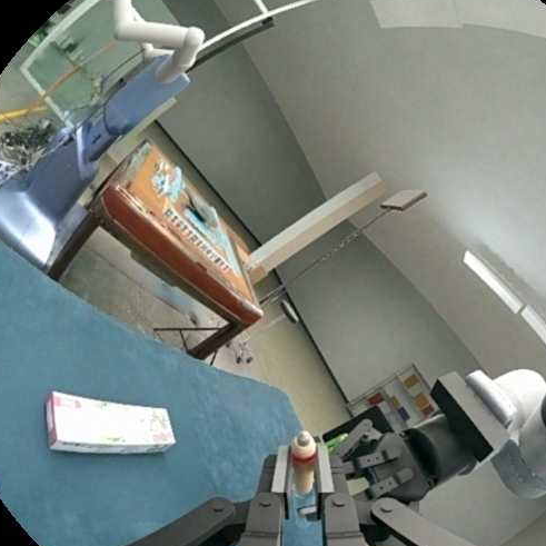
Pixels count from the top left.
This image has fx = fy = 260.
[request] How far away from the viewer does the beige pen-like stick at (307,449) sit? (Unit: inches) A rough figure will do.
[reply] around 4 in
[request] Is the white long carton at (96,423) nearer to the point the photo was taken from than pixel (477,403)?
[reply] nope
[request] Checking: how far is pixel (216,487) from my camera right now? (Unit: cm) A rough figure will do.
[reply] around 34 cm
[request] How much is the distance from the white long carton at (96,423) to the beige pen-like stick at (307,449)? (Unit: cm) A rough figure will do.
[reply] around 28 cm
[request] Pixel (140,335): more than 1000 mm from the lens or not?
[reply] nope
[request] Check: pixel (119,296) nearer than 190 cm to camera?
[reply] yep
